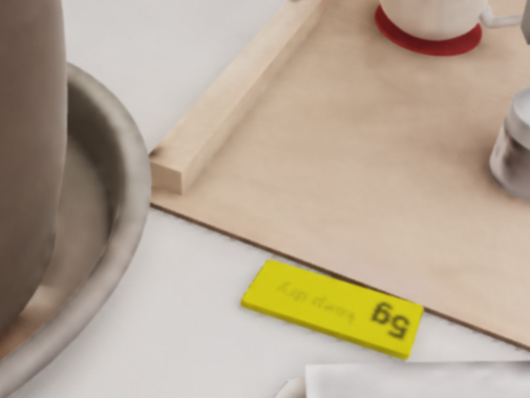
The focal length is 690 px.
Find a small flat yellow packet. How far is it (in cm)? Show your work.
Location: (358, 305)
Endpoints: (252, 283), (416, 333)
Span in the image = sqrt((416 - 252)^2 + (333 - 283)^2) = 171 px
True span: about 8.5 cm
Distance from the camera = focal length * true span / span in the image = 690 * 8.5 / 171 = 34.3 cm
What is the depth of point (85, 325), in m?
0.281
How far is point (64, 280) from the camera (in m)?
0.333
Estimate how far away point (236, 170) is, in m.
0.406
